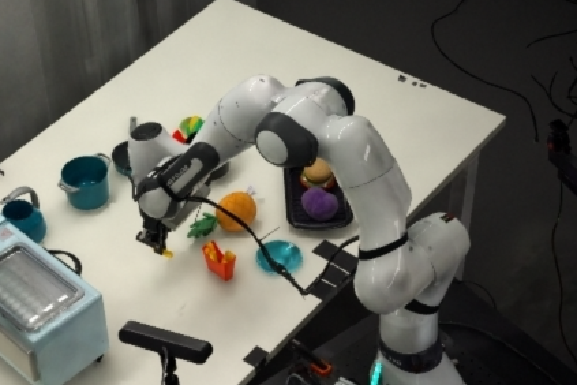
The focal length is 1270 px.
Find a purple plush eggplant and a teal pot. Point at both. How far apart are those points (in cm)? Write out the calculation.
Purple plush eggplant: pixel (318, 198), depth ~ 294.9 cm
Teal pot: pixel (79, 179), depth ~ 314.0 cm
Gap across the image ~ 56.4 cm
Depth gap = 314.0 - 294.9 = 19.1 cm
Total distance = sqrt(gap across the image**2 + depth gap**2) = sqrt(56.4**2 + 19.1**2) = 59.5 cm
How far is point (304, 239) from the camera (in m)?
2.945
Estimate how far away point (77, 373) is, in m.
2.683
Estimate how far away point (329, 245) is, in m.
2.926
